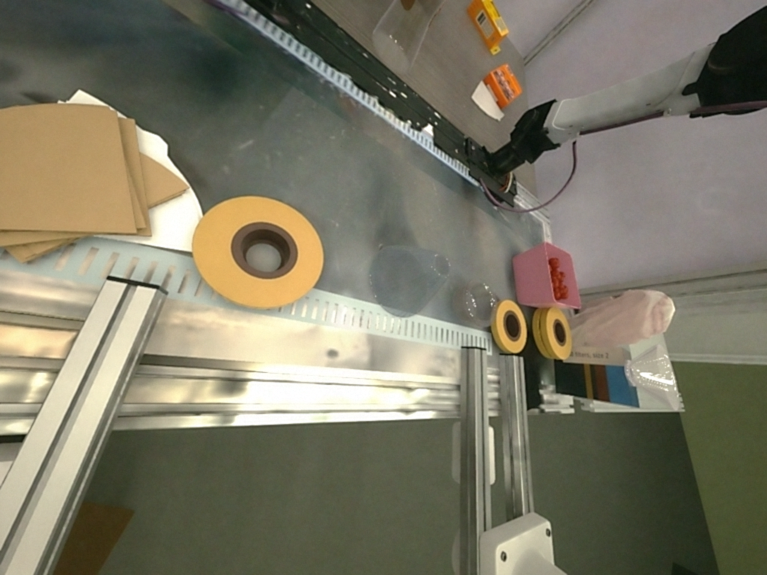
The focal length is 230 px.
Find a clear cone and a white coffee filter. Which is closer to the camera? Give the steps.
Clear cone: pixel (390, 284), depth ≈ 30.3 cm
White coffee filter: pixel (486, 103), depth ≈ 65.3 cm
Comparison: 30.3 < 65.3
Closer: clear cone
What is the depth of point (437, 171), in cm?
46.0
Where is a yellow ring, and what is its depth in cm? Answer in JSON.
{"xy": [219, 245], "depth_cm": 21.1}
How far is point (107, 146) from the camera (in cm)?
19.0
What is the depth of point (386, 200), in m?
0.370
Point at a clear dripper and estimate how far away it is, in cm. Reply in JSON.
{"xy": [646, 373], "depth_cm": 41.1}
